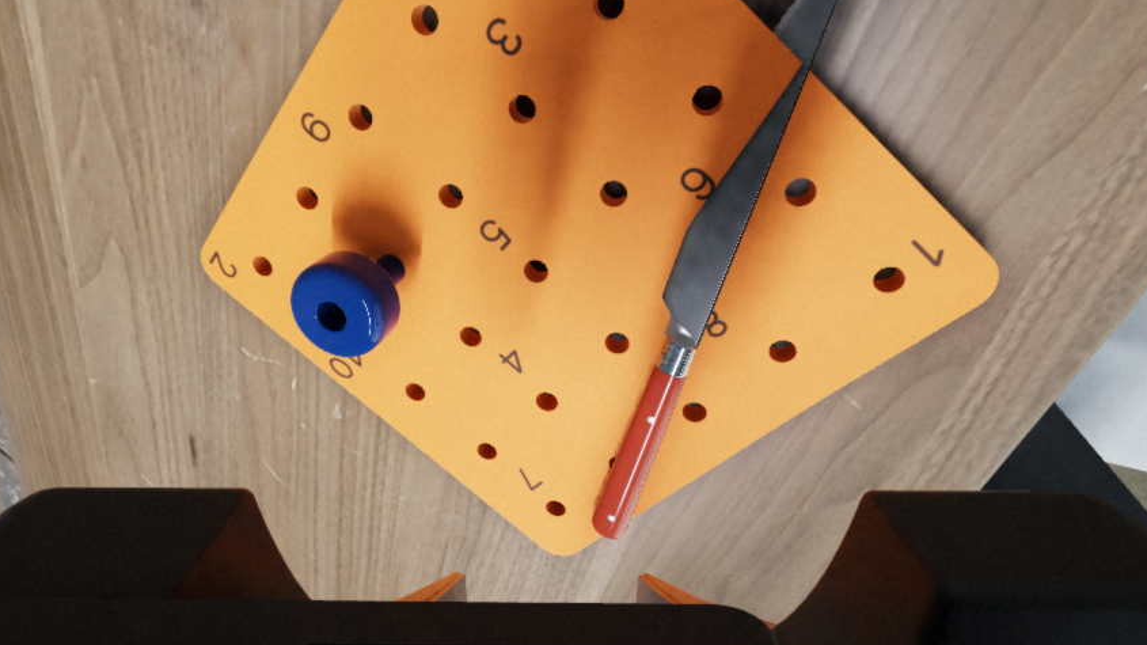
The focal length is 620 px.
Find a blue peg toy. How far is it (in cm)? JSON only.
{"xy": [350, 291], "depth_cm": 19.0}
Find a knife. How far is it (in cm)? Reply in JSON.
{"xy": [637, 455], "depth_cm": 23.1}
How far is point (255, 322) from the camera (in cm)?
27.3
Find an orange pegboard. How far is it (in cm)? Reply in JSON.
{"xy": [554, 481], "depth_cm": 25.9}
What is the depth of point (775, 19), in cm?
17.6
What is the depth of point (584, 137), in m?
0.19
